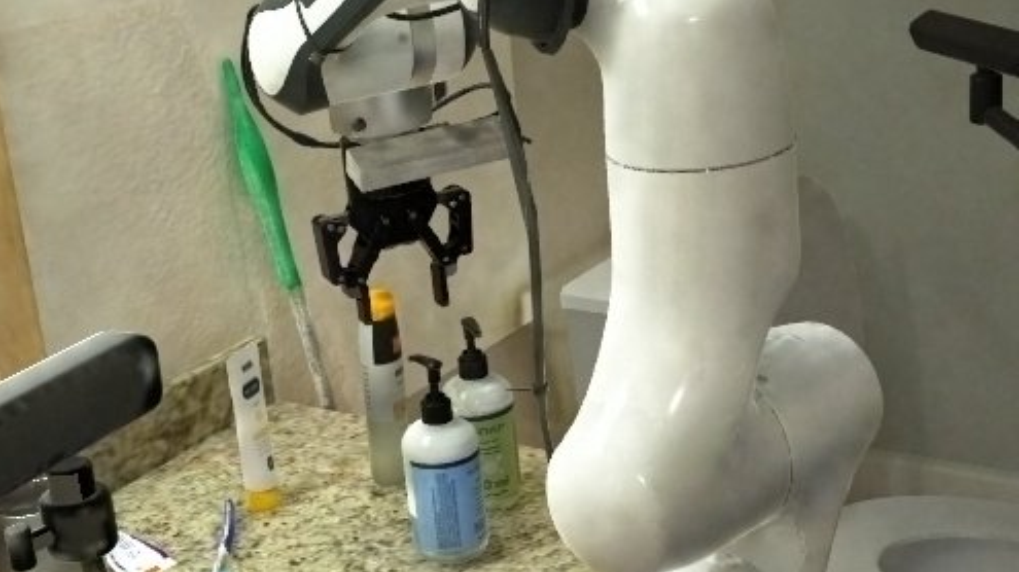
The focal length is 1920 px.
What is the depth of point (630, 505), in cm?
110.1
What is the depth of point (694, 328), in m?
1.11
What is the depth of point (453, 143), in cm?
157.9
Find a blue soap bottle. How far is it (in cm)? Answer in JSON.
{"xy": [431, 482], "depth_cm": 166.8}
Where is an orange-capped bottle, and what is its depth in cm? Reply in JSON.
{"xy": [388, 389], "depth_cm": 183.4}
